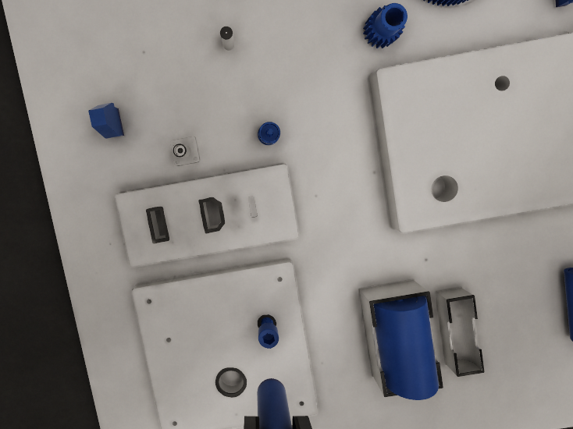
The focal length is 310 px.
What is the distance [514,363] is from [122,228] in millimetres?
291

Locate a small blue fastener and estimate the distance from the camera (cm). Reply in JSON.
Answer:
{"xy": [270, 335], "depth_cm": 20.8}

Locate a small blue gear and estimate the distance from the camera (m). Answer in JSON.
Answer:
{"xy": [379, 31], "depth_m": 0.192}

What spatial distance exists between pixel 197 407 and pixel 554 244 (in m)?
0.272

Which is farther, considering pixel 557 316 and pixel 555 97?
pixel 557 316

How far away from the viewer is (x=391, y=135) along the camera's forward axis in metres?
0.203

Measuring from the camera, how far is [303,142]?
211 millimetres

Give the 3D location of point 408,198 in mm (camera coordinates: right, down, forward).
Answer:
(76, -12, 212)

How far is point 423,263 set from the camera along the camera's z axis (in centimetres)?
23.5

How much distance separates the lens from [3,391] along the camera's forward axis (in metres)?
0.225

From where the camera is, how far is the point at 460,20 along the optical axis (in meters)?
0.209

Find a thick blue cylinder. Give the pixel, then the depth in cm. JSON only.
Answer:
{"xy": [404, 327], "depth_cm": 20.5}

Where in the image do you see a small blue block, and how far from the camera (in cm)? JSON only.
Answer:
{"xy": [104, 123], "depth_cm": 17.0}

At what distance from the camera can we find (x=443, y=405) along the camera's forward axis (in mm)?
256

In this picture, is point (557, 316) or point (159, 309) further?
point (557, 316)

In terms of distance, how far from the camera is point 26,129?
0.638 ft

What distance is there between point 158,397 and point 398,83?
0.264 meters

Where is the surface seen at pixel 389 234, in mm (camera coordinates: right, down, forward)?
(69, 12, 229)

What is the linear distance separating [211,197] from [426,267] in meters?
0.157

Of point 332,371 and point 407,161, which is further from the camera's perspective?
point 332,371

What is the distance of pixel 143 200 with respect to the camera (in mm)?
197
